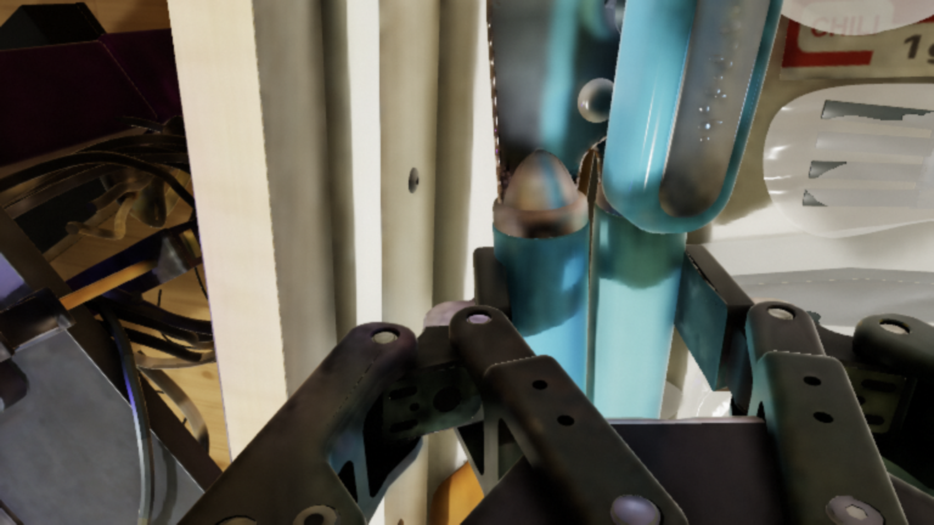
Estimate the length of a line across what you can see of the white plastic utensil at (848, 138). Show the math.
Real span: about 4.3 cm
Edge pixels: (848, 85), (848, 230)
Span in pixels = 230 - 85 = 145 px
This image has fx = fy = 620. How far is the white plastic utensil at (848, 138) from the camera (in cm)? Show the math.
Distance from the camera = focal length * real span / span in pixels = 620 * 4.3 / 145 = 18.4 cm
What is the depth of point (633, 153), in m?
0.122
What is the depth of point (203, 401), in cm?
129.7
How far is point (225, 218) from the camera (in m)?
0.141
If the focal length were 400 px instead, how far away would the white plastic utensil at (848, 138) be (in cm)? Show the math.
Distance from the camera = focal length * real span / span in pixels = 400 * 4.3 / 145 = 11.9 cm
